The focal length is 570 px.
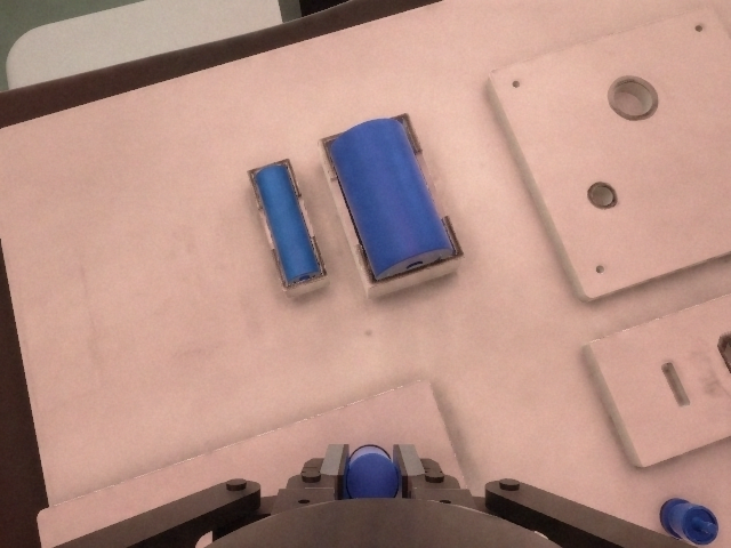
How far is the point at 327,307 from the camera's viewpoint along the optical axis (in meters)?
0.235

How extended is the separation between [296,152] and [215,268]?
6.3cm

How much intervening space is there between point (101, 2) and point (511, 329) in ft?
4.056

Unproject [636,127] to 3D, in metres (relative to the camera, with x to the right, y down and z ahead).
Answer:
(0.118, -0.064, 0.246)

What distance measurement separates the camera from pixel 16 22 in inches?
44.82

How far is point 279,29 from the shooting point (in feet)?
1.001

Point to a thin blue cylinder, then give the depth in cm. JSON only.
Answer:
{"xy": [287, 219], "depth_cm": 23.0}

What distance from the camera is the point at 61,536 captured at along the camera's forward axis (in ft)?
0.660

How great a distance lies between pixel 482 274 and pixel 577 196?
51mm

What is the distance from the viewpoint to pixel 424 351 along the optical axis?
23.1cm

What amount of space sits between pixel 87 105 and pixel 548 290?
0.222 metres

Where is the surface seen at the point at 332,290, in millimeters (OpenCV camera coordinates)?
(-14, 7, 237)

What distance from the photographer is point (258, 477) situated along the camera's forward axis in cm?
20.6

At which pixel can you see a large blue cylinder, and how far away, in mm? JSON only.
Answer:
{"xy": [374, 179], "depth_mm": 215}

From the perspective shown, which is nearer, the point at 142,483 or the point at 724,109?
the point at 142,483

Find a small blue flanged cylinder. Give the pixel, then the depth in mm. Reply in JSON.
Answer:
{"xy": [672, 517], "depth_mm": 209}

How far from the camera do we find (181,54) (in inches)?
11.67

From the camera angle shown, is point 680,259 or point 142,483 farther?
point 680,259

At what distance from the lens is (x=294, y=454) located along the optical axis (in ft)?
0.682

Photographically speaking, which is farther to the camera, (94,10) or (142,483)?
(94,10)
